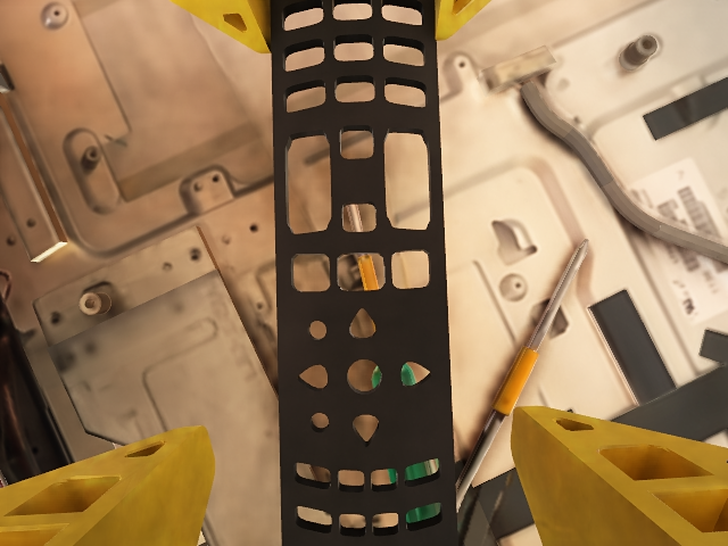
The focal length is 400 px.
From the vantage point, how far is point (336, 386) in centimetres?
11.3

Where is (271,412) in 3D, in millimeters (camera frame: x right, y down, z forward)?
(-47, 71, 203)

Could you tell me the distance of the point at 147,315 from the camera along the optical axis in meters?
0.205

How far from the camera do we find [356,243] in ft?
0.377

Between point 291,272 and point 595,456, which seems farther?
point 291,272

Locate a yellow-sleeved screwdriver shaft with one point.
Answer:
[493, 425]

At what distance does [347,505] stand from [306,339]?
47 millimetres

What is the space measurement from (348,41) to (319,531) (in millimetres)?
143

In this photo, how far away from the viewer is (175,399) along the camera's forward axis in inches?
7.99

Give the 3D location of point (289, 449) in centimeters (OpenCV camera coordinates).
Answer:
(-2.1, 5.0, 11.3)

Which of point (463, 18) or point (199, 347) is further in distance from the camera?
point (199, 347)

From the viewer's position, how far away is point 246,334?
0.672 ft

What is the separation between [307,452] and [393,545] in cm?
3.5

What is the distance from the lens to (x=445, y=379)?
0.372 ft

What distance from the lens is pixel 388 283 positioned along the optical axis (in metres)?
0.114

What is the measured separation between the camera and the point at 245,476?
7.93 inches

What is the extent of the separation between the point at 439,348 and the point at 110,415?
181 millimetres

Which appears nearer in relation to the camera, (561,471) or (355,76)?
(561,471)
